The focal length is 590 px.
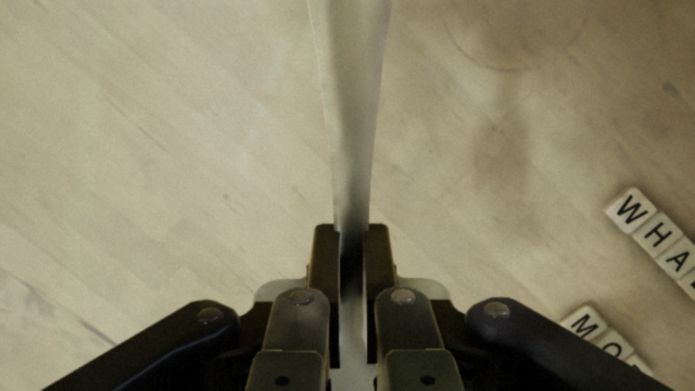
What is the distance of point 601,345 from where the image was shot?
32.0cm

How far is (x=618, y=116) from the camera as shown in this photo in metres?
0.283

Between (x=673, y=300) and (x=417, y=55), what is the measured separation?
0.192 metres

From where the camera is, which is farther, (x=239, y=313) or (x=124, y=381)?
(x=239, y=313)

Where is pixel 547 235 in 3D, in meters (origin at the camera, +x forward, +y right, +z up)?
(0.305, 0.104, -0.021)

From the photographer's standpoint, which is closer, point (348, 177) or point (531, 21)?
point (348, 177)

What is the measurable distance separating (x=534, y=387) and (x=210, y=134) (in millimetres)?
211

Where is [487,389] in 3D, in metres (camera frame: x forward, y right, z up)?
(0.118, 0.028, -0.039)

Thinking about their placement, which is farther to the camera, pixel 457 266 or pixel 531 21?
pixel 457 266

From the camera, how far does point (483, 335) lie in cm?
11.4

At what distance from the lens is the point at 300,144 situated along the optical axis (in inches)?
11.43

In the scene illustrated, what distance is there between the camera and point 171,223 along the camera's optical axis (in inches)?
12.03

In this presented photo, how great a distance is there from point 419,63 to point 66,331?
24.2 cm

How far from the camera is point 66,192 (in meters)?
0.301

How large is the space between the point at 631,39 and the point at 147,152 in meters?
0.238

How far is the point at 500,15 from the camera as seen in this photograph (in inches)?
10.57

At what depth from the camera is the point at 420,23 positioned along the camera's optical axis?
0.270m
